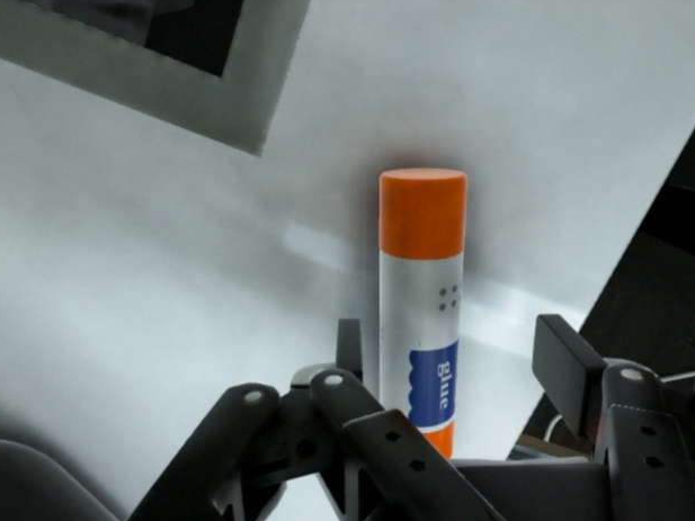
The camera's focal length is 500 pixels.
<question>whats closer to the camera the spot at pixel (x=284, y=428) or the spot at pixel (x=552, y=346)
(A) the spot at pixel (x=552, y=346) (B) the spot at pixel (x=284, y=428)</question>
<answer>(B)</answer>
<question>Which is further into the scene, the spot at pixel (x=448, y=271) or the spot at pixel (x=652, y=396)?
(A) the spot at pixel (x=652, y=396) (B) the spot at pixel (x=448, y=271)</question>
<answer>(B)</answer>
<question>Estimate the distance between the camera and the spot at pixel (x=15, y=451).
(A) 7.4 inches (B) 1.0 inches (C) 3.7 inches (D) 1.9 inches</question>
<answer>(A)</answer>
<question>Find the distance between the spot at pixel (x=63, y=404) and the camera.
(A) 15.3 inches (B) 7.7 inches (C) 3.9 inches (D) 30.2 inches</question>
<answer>(B)</answer>
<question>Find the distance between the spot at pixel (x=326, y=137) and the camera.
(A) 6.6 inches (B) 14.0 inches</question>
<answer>(A)</answer>
